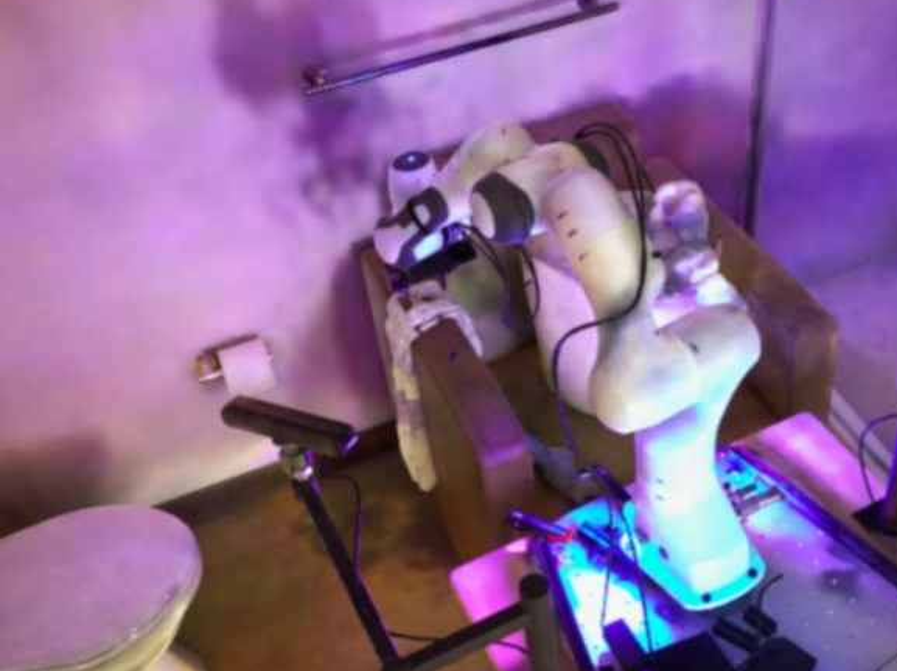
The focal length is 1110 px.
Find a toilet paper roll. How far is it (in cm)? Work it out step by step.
Location: (235, 362)
Endpoints: (239, 345), (254, 394)
Size in the image = sqrt((254 - 239)^2 + (394 - 345)^2) = 51 px
Actual size ≈ 11.6 cm
Distance = focal length * actual size / size in the image = 1110 * 11.6 / 51 = 252.5 cm
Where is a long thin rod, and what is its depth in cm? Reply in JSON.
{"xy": [316, 75], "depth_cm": 221.5}
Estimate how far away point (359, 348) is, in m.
2.71
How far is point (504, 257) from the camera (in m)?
2.44
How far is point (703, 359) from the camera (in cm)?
143.3
